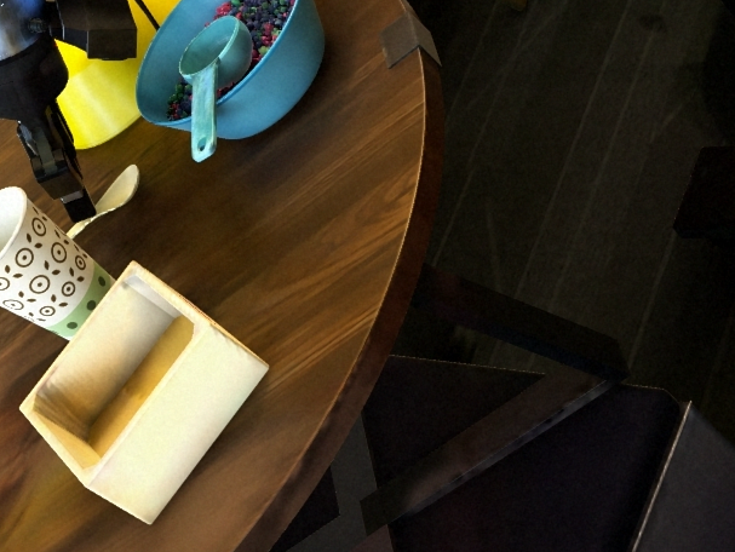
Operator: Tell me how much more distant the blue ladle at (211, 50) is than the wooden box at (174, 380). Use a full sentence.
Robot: The depth gap between the wooden box at (174, 380) and the farther blue ladle at (211, 50) is 0.22 m.
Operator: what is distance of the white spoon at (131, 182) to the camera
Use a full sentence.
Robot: The estimated depth of the white spoon at (131, 182) from the camera is 1.30 m.
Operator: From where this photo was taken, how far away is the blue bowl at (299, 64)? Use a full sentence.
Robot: In this image, the depth of the blue bowl at (299, 64) is roughly 1.18 m.
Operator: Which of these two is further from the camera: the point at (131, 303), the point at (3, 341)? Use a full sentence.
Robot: In this photo, of the point at (131, 303) and the point at (3, 341), the more distant one is the point at (3, 341).
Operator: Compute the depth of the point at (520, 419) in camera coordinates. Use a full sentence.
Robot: Relative to the camera, the point at (520, 419) sits at a depth of 1.46 m.
